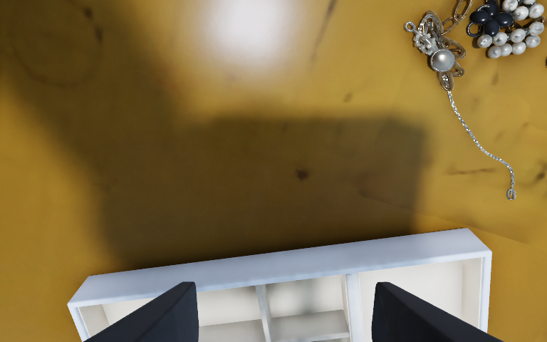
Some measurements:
- Estimate the straight-line distance from the gripper tips to the silver necklace at 446,60. Report lengths in centimeters.
- 13.8cm
- Estimate the straight-line distance from the gripper tips to the surface at 278,115. Report lengths in centimeters.
- 11.6cm
- Estimate the straight-line distance from the gripper tips to the gold link chain at 457,21. Report lengths in centimeters.
- 15.0cm
